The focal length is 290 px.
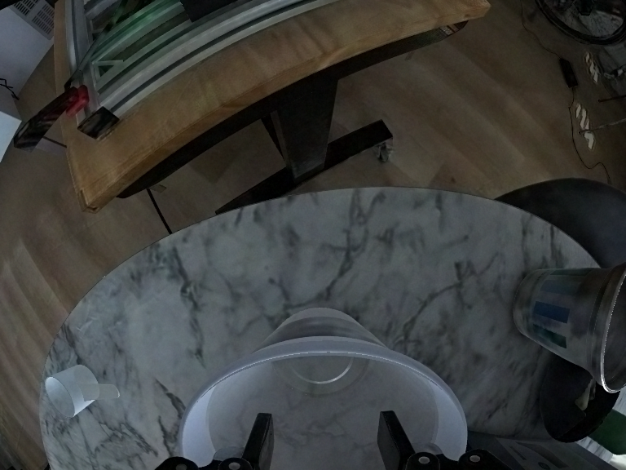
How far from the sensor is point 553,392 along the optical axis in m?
0.189

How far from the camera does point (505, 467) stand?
5.9 centimetres

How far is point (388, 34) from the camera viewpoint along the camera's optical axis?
0.270m

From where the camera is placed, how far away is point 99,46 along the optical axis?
0.224 m

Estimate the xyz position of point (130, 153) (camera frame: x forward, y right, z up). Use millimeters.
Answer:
(257, -196, 87)

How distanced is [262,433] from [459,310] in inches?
7.63

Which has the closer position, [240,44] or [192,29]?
[192,29]

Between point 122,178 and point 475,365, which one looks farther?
point 122,178

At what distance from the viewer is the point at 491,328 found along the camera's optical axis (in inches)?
8.72

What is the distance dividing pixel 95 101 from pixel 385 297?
34.7 centimetres

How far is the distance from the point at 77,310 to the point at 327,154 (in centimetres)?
76.5

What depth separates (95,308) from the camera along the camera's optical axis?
0.731ft

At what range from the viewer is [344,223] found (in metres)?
0.225

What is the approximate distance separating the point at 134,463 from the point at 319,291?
313 millimetres

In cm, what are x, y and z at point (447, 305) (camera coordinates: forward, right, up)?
(22.3, 11.6, -6.1)

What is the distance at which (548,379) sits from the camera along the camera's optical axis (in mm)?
207
